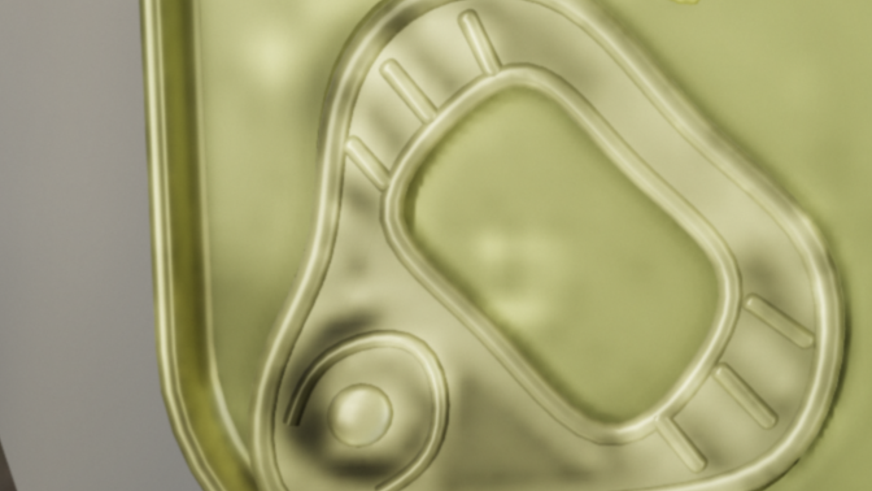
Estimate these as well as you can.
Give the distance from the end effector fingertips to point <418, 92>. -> Roughly 1.9 cm
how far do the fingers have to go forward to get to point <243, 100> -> Roughly 1.5 cm
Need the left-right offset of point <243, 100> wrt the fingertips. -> Left: 1.9 cm
